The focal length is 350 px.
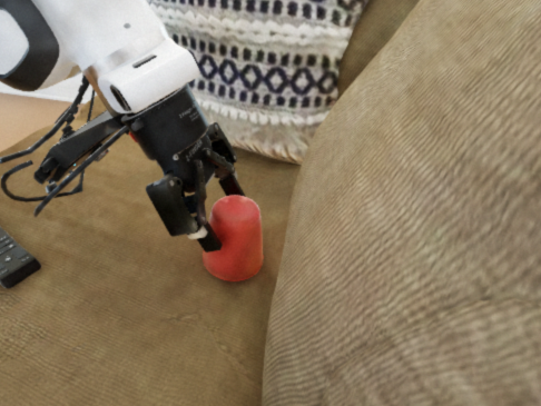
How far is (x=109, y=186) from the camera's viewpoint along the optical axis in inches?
21.17

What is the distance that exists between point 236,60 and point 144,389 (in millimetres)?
495

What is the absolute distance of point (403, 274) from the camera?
0.604 feet

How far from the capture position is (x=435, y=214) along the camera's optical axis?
171 mm

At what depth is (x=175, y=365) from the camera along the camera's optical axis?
0.33 metres

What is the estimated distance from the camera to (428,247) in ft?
0.57

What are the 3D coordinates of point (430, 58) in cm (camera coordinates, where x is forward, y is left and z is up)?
(21.3, -9.1, 8.4)

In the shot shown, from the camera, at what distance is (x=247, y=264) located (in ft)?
1.38

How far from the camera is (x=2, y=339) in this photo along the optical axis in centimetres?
33.6

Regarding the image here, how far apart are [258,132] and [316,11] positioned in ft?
0.67

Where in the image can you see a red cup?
[235,231]

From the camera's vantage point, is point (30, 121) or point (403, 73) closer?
point (403, 73)

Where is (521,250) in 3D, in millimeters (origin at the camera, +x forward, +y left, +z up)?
(140, -92, -18)

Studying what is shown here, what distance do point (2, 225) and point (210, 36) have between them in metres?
0.42

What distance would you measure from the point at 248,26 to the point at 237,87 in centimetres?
9.7

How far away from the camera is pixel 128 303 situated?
0.38 m

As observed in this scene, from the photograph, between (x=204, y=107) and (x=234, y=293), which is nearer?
(x=234, y=293)

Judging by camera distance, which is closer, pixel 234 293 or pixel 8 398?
pixel 8 398
